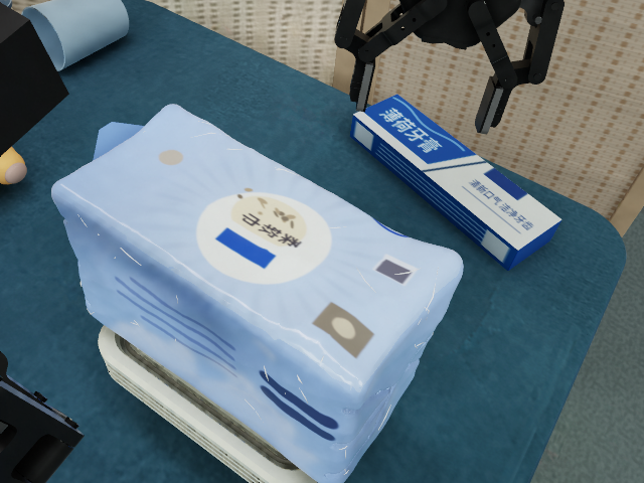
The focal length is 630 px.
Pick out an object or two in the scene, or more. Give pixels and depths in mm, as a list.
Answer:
- light blue wipes pack (245,274): 299 mm

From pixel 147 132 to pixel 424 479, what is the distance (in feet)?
0.989

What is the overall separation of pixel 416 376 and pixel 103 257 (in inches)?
10.62

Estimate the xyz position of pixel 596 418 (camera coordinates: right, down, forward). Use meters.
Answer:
(0.559, 0.360, 1.286)

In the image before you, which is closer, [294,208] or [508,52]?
[294,208]

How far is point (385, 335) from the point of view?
284mm

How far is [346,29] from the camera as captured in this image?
16.72 inches

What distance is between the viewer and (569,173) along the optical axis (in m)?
0.917

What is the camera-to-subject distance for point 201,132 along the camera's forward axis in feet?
1.175

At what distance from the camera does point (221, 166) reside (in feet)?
1.127

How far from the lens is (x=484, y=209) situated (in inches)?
23.00

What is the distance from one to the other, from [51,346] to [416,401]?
0.937 ft

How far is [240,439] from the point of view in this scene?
1.236 ft

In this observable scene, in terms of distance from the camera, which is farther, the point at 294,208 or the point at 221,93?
the point at 221,93

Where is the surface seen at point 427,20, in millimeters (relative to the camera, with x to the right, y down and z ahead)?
(69, -144, 412)

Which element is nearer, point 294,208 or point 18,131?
point 18,131

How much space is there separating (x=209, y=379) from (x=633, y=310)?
1.368m

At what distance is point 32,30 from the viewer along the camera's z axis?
0.467 feet
